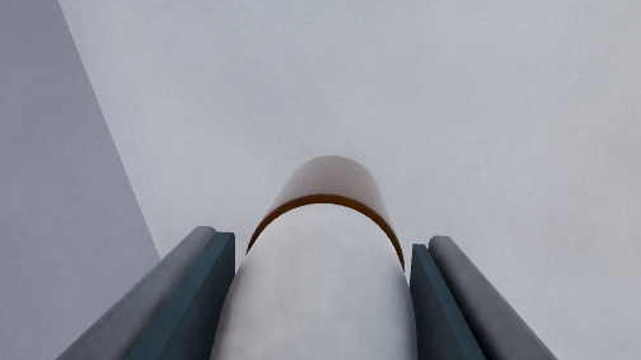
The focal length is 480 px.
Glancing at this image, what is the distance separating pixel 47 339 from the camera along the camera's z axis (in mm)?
248

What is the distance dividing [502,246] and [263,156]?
0.388 feet

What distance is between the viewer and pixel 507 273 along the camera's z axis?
22.5 centimetres

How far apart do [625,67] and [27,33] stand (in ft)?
0.869

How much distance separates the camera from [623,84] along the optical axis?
21.0 centimetres

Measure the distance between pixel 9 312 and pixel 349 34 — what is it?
22.0 cm

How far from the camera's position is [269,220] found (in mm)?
92

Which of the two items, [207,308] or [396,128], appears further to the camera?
[396,128]

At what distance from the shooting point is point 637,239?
8.67 inches

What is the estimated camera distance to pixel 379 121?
8.50 inches

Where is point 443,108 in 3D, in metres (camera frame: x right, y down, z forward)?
(0.055, -0.032, 0.214)

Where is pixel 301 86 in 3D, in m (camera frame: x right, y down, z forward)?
(-0.008, -0.042, 0.215)

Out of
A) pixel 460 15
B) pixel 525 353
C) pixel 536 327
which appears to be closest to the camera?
pixel 525 353

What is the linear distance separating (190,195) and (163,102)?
43 mm

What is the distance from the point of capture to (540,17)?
206mm

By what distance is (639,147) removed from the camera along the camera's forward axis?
0.701 feet

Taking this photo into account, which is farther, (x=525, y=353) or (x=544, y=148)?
(x=544, y=148)

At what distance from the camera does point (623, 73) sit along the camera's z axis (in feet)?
0.685

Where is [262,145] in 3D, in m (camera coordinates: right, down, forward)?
(-0.026, -0.016, 0.220)

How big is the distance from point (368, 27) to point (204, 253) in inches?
6.47

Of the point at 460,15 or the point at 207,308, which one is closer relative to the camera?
the point at 207,308

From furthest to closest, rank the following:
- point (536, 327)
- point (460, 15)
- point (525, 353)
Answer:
point (536, 327), point (460, 15), point (525, 353)

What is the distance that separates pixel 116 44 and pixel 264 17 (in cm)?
6.7
